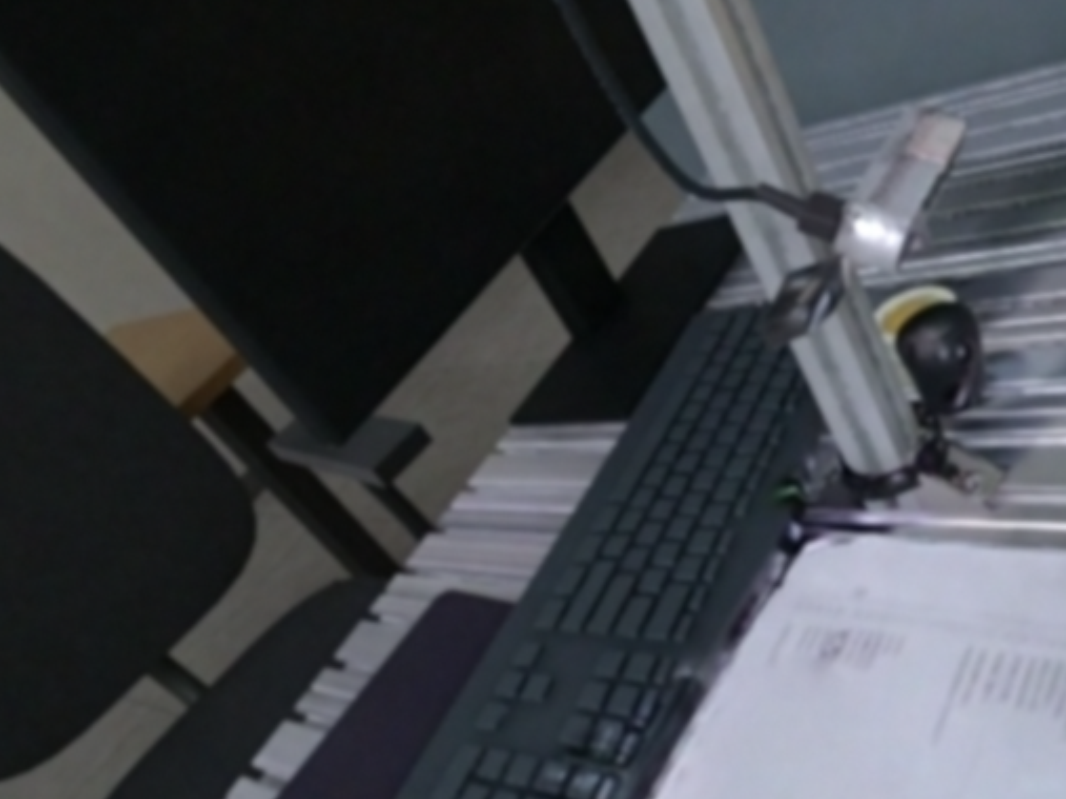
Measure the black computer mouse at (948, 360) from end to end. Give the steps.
True size ≈ 6.0 cm
Edge pixels: (922, 307), (971, 405)
Size in pixels = √((971 - 922)² + (405 - 307)²) = 110 px
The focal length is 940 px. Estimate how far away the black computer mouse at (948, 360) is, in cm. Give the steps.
Depth = focal length × true size / size in pixels = 940 × 6.0 / 110 = 51.3 cm
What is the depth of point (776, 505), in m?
0.507
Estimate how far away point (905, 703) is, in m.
0.396
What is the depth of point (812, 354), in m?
0.433
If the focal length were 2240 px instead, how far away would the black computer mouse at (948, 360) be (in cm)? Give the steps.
Depth = focal length × true size / size in pixels = 2240 × 6.0 / 110 = 122.2 cm
